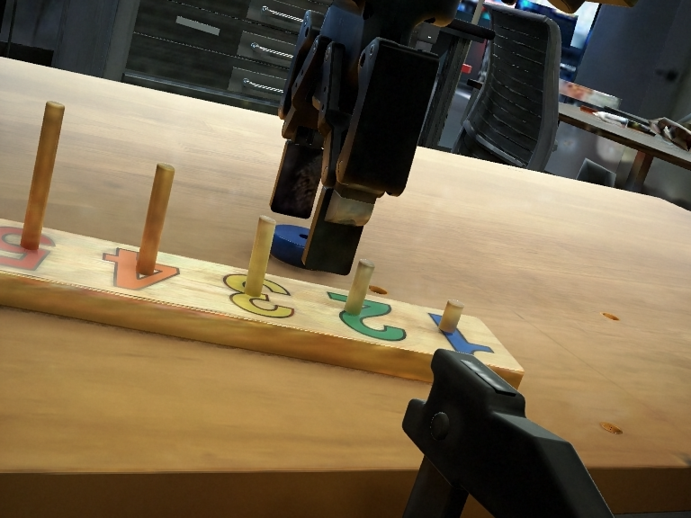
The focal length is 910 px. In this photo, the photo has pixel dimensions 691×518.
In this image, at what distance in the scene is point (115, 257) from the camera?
34.2 centimetres

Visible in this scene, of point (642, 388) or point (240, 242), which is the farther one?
point (240, 242)

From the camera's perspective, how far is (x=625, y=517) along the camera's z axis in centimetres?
204.5

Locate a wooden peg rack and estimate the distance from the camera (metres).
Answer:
[71, 288], 0.305 metres

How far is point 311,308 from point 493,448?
0.147m

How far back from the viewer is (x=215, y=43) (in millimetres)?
1819

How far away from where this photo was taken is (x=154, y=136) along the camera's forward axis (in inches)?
24.58

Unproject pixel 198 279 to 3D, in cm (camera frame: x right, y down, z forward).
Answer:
(-5.6, 0.8, 34.6)

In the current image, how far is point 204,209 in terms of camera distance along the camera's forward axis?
0.486m

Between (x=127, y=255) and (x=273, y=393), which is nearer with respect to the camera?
(x=273, y=393)

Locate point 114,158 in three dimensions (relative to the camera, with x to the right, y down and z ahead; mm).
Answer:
(-135, -59, 534)

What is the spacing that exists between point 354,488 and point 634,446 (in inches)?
5.20

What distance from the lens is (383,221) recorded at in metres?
0.581

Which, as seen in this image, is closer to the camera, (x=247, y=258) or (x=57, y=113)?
(x=57, y=113)

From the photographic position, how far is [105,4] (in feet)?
5.858

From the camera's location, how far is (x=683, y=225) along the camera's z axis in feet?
3.195

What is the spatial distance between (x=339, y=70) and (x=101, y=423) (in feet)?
0.673

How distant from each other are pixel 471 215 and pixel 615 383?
28.9cm
